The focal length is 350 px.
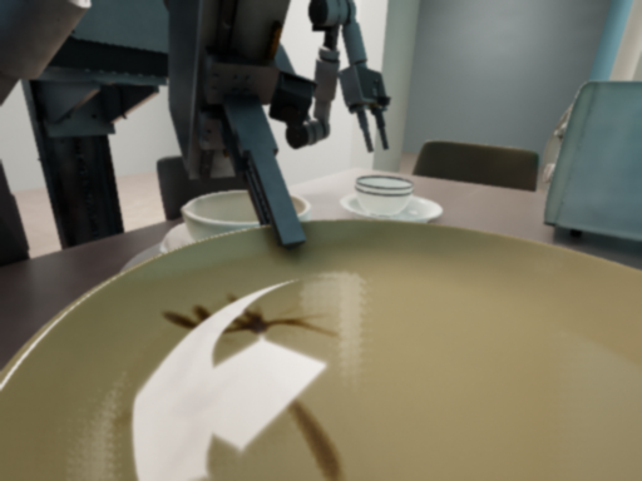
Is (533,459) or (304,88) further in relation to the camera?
(304,88)

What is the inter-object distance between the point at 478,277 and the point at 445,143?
1156 millimetres

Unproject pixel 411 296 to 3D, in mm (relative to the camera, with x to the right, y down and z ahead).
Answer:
(38, 23, 148)

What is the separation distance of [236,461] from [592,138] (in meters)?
0.725

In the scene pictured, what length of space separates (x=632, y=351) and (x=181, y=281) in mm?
156

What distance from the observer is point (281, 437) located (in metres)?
0.079

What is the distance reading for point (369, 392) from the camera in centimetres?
9.4

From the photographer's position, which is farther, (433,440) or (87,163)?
(87,163)

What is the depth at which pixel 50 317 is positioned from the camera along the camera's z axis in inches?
14.39

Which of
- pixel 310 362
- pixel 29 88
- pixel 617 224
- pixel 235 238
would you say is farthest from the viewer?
pixel 29 88

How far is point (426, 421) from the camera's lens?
0.085m

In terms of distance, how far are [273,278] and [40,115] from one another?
2.774 feet

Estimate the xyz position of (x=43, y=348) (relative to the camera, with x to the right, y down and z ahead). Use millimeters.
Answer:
(-63, 25, 80)

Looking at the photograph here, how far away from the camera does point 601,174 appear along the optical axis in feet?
1.938

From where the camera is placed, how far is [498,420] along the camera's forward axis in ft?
0.283

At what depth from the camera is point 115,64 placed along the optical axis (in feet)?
2.005

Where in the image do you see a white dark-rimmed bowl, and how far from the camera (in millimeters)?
(395, 184), 742 millimeters

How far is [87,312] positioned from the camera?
0.319 ft
